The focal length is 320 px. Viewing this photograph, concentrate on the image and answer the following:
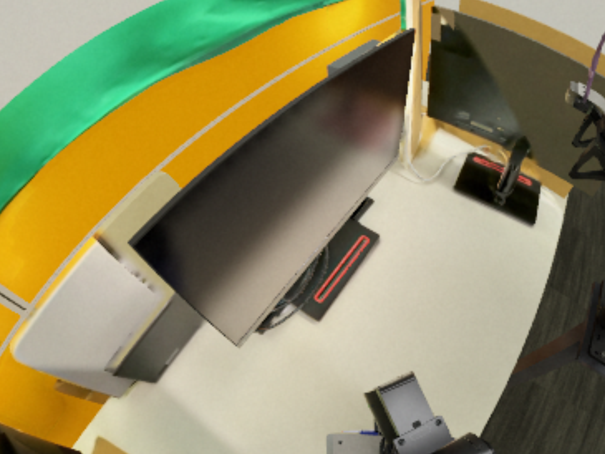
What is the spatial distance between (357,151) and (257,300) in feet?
0.864

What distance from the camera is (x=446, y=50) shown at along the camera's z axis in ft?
1.923

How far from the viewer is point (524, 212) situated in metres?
0.658

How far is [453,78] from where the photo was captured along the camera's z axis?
0.627 metres

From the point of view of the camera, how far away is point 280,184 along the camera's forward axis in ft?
1.172

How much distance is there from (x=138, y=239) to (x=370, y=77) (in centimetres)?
34.2

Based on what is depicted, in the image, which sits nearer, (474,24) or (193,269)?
(193,269)

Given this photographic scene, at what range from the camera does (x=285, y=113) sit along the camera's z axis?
303 mm

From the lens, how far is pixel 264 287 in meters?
0.440

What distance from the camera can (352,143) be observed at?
1.474 ft

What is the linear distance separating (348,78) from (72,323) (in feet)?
1.662

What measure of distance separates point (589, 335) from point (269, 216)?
68.2 centimetres

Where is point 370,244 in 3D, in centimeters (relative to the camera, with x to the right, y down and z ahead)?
(14.0, 3.5, 65.4)

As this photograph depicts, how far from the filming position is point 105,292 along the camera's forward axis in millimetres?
421

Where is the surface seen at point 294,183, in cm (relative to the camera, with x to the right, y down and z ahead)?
(-1.0, -5.2, 37.8)

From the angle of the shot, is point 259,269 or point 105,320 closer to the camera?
point 259,269

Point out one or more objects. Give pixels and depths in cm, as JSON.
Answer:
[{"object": "black monitor", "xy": [474, 58], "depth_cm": 56.2}, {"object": "dark grey rectangular panel", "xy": [179, 315], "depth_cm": 52.7}]
